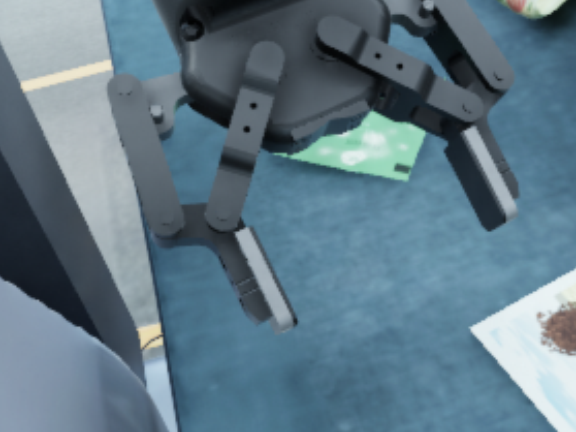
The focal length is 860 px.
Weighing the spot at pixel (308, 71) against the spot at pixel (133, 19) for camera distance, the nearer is the spot at pixel (308, 71).
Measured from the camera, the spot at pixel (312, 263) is nineteen inches away.
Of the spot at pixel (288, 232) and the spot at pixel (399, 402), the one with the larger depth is the spot at pixel (288, 232).
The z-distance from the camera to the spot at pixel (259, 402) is seventeen inches.
